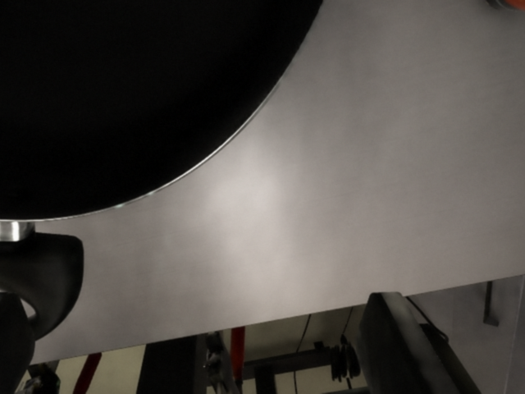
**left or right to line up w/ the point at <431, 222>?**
right

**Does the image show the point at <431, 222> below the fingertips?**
no

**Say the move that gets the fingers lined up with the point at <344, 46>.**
80 mm to the right, 46 mm up

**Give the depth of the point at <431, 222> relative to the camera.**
roughly 273 mm

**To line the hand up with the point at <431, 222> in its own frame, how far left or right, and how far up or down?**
163 mm to the right, 76 mm down

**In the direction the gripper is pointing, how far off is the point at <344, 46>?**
roughly 150 mm

